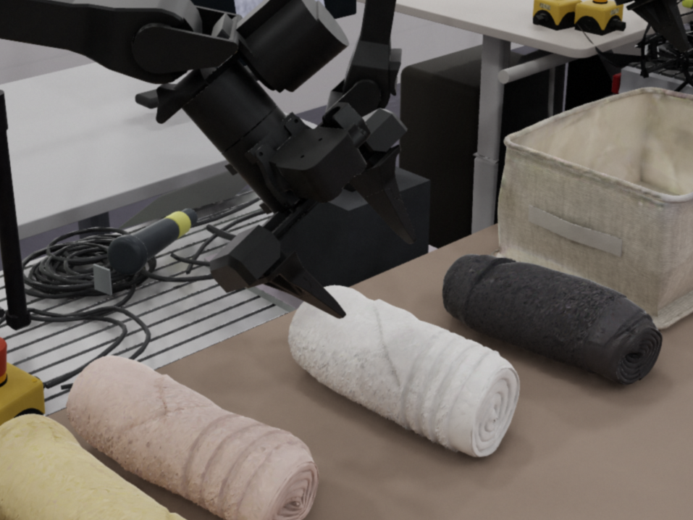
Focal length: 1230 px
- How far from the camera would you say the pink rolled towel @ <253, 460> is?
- approx. 889 millimetres
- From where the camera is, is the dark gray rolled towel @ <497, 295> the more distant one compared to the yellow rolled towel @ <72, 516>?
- yep
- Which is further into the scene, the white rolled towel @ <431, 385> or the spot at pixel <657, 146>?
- the spot at pixel <657, 146>
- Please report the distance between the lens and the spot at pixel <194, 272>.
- approx. 1624 millimetres
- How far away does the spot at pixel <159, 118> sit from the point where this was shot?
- approx. 933 millimetres
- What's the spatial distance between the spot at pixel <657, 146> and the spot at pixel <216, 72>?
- approx. 710 millimetres
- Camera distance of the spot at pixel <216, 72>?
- approx. 918 millimetres
